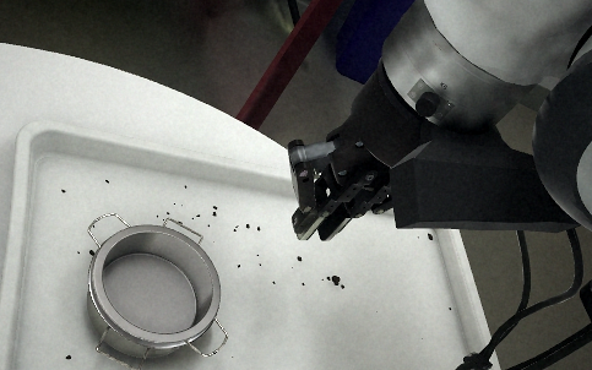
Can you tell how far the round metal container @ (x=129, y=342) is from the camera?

~20.3 inches

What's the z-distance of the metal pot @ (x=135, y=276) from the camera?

~22.0 inches

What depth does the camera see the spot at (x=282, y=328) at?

~24.0 inches

